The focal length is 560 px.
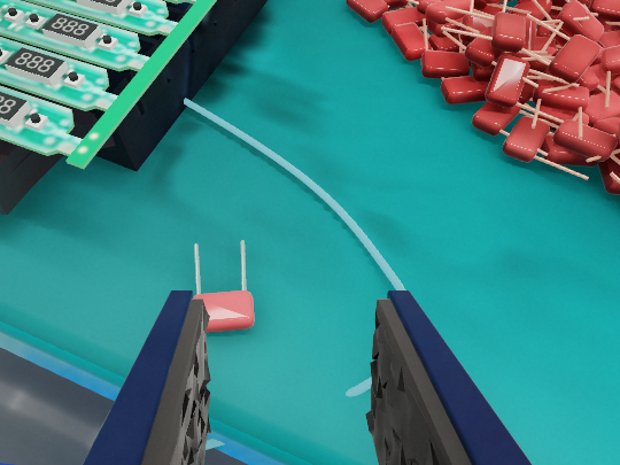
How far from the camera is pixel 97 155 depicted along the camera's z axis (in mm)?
175

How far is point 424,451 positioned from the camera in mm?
66

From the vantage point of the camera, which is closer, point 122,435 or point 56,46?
point 122,435

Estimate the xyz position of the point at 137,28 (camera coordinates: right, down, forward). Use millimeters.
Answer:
(-52, -62, 163)

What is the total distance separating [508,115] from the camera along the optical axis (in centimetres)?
18.5

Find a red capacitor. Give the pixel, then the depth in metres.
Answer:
(235,311), 0.145 metres

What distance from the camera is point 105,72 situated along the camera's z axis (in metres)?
0.152

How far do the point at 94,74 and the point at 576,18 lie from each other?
0.159 m

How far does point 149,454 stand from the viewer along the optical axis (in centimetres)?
5.8

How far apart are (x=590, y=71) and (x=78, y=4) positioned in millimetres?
167

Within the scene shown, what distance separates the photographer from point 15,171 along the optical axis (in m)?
0.147

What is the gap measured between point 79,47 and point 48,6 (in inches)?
1.00

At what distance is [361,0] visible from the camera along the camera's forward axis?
0.215 meters

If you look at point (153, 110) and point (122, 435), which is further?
point (153, 110)

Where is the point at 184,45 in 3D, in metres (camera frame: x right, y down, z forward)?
(-0.041, -0.061, 0.177)

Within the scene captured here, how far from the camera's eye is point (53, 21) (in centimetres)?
15.9

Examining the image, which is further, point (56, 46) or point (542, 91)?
point (542, 91)
